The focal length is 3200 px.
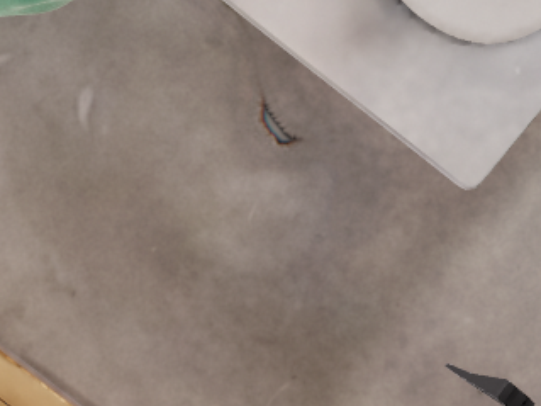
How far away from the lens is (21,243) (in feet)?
12.98

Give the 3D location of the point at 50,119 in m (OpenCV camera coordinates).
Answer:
(-0.274, -0.103, 3.964)

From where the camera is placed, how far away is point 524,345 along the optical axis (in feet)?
12.90

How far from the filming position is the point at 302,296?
12.940 ft

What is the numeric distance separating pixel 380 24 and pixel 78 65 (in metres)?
0.83

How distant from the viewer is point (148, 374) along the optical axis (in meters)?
3.94

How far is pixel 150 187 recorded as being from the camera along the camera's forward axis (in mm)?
3956

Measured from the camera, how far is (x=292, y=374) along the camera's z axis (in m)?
3.94

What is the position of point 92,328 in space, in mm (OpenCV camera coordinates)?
(-220, 155, 3949)

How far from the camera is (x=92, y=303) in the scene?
395.1cm

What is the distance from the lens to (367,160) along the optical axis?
3.95 metres

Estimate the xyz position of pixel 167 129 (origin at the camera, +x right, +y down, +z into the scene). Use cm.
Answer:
(-12.8, -9.0, 395.9)

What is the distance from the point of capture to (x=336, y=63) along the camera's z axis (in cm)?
320.9
